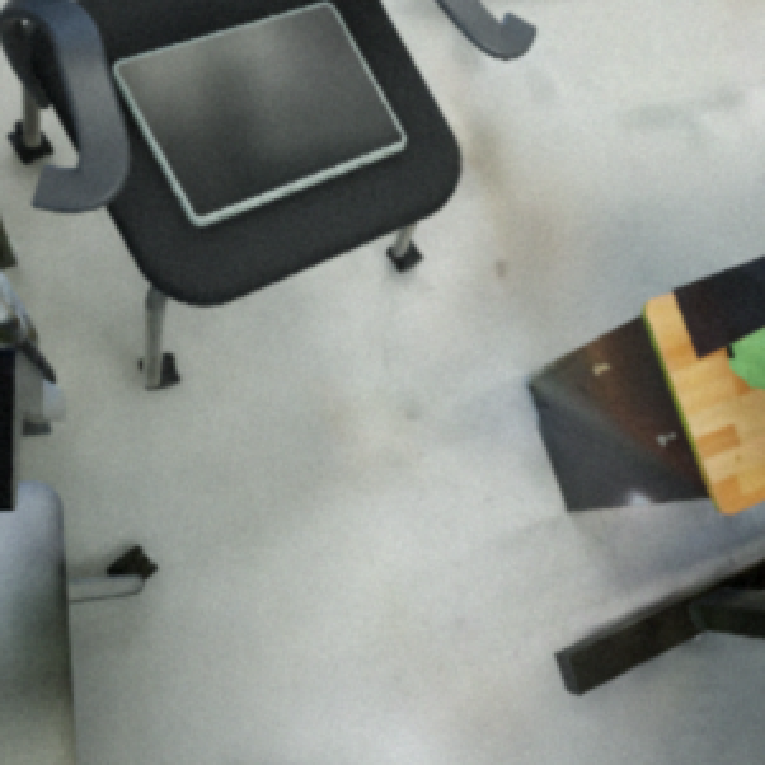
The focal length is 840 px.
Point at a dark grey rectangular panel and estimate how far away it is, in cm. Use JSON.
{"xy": [217, 102], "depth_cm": 103.5}
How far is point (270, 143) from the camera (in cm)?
104.7
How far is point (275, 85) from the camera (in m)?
1.07
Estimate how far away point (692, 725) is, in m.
1.59
